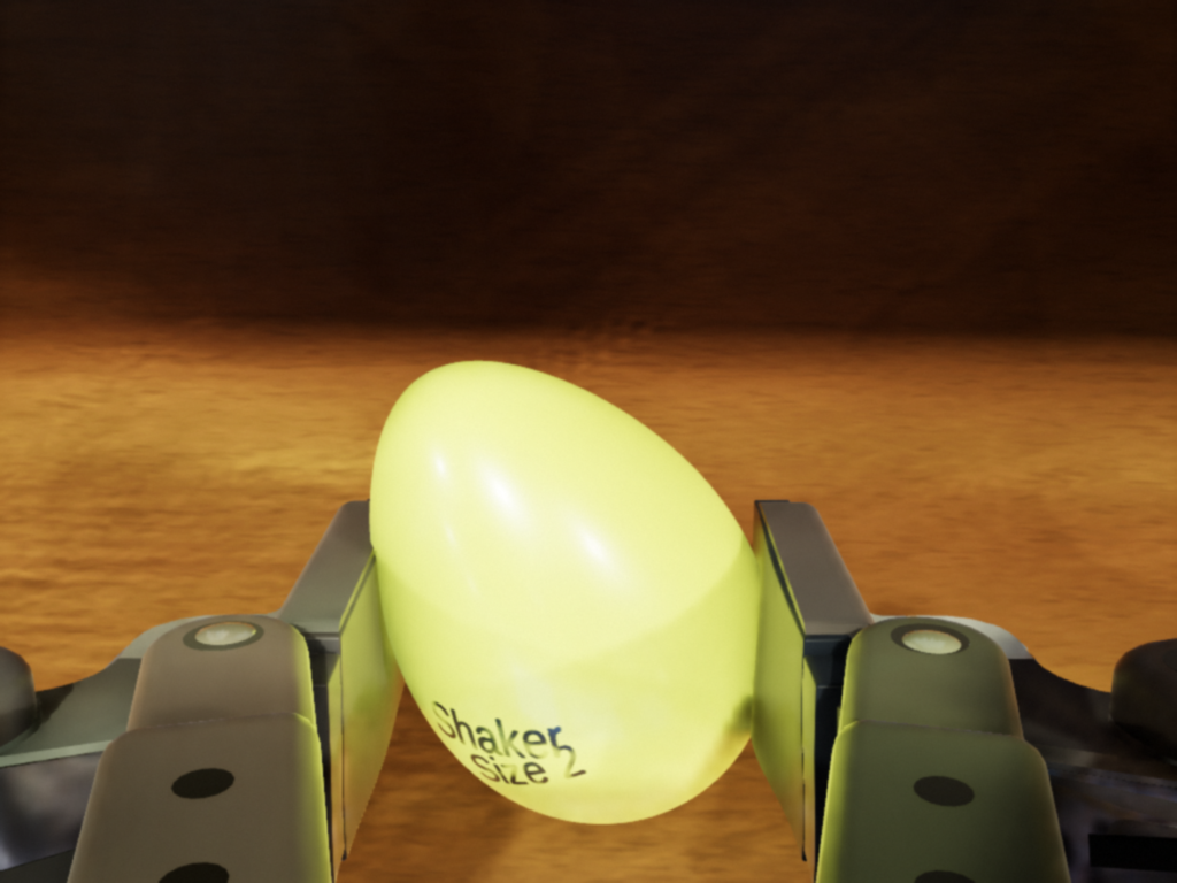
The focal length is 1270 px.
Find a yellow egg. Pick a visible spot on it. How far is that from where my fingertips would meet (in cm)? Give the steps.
Where the fingertips would meet: at (580, 588), depth ≈ 14.2 cm
Yellow egg: at (508, 516), depth ≈ 11.1 cm
Forward = object depth - fingertip depth = 11.1 - 14.2 = -3.1 cm
Right of the fingertips ≈ -0.6 cm
Down from the fingertips ≈ -1.0 cm
Total distance = √(forward² + right² + down²) = √((-3.1)² + (-0.6)² + (-1.0)²) = 3.3 cm
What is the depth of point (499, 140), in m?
0.223
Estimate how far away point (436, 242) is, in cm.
21.3
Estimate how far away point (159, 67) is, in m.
0.229
